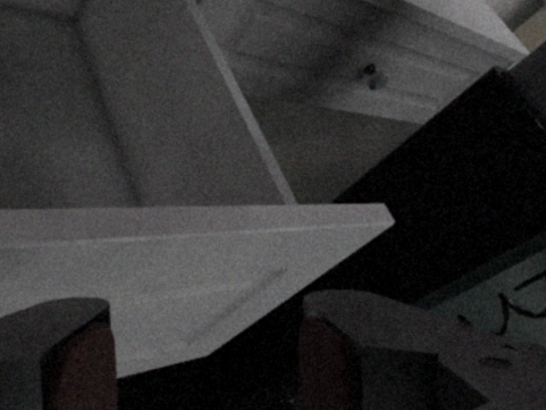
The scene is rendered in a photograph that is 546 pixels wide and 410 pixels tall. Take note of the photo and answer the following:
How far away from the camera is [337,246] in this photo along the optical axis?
322 mm

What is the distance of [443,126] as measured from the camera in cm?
49.4

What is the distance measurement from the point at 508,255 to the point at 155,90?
0.356 metres

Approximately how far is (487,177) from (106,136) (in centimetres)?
35.7

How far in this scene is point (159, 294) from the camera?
0.271 m

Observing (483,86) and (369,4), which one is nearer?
(483,86)

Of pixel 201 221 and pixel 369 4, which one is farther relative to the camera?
pixel 369 4

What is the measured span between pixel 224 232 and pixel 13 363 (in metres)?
0.142

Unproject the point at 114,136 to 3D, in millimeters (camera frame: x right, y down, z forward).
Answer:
(-162, -69, 505)

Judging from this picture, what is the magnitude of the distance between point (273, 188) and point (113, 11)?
0.965 ft

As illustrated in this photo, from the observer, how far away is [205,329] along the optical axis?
380 millimetres

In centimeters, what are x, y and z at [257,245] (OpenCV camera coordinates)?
(-0.8, 2.1, 26.0)

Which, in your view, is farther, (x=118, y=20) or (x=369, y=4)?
(x=369, y=4)

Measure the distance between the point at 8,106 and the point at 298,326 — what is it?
1.319 ft

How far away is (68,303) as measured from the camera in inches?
5.20

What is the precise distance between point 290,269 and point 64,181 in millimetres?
234

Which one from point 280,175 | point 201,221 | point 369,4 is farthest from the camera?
point 369,4

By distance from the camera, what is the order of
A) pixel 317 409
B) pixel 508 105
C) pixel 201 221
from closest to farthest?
pixel 317 409
pixel 201 221
pixel 508 105

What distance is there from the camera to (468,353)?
0.305 ft

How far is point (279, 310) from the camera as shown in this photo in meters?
0.645

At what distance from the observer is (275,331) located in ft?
2.134

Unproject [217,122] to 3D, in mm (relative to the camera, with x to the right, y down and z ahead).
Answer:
(-43, -63, 389)

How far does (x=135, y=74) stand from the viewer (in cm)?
47.5
